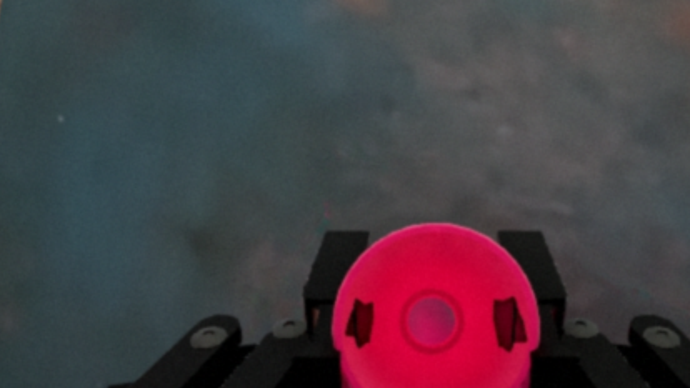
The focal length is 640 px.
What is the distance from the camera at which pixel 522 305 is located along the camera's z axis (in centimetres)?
8.0

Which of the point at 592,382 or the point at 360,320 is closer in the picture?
the point at 592,382

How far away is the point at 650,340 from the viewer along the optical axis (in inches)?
2.98

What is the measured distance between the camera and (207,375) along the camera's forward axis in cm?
8.0

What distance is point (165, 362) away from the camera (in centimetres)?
8.0

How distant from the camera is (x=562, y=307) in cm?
8.4

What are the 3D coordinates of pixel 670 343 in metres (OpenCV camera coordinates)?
(0.041, 0.019, 0.075)

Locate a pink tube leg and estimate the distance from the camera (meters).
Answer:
(429, 387), 0.112 meters

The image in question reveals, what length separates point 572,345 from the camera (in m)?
0.077

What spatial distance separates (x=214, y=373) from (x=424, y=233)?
0.032 metres

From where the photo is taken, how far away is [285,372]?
0.077m

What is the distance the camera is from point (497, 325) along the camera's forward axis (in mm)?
104

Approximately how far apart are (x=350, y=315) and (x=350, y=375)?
10mm

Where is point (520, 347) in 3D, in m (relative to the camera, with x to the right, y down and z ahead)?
(0.023, 0.020, 0.081)
